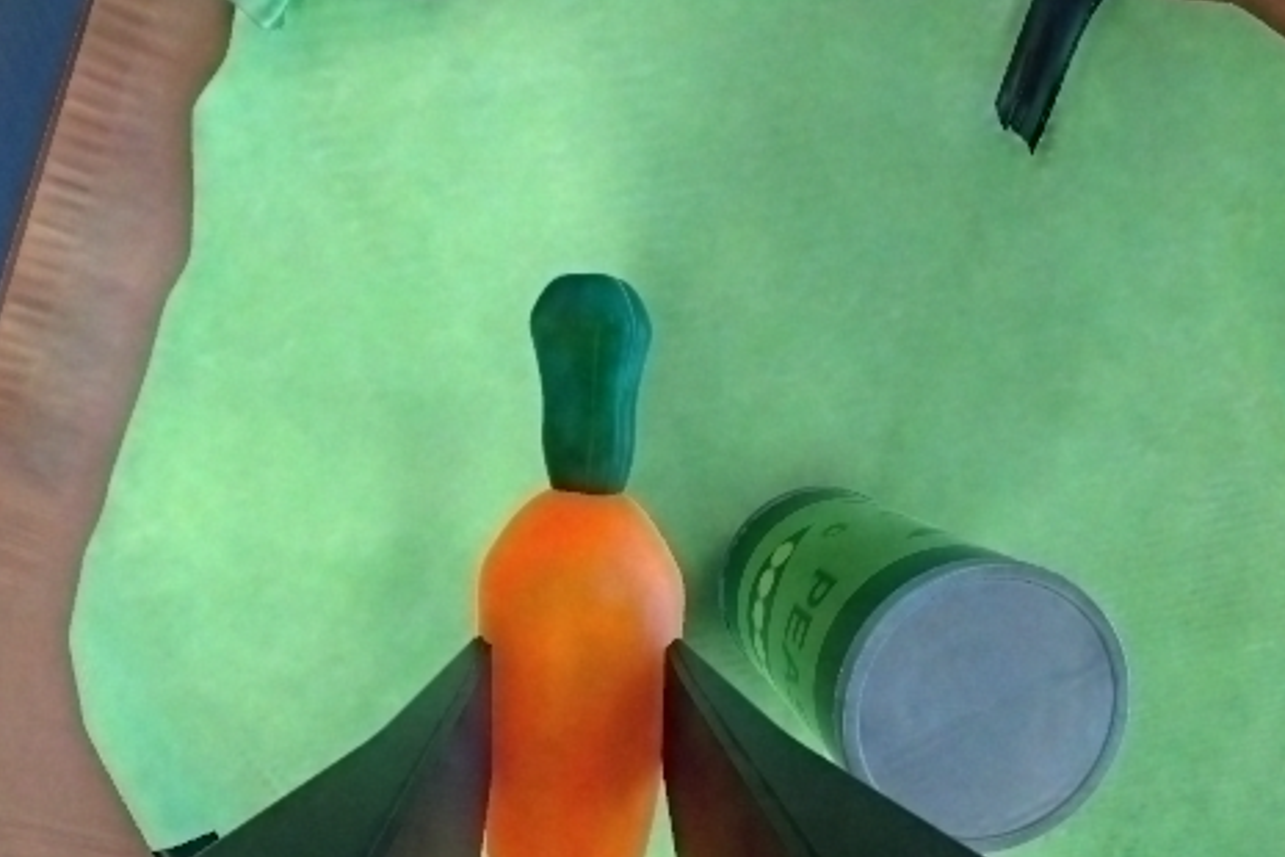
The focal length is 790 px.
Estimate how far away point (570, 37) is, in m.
0.155
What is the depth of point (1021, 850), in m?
0.186
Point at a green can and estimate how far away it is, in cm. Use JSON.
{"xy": [874, 595], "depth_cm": 11.6}
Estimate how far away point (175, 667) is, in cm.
16.2
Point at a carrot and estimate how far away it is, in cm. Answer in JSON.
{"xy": [592, 656], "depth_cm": 9.8}
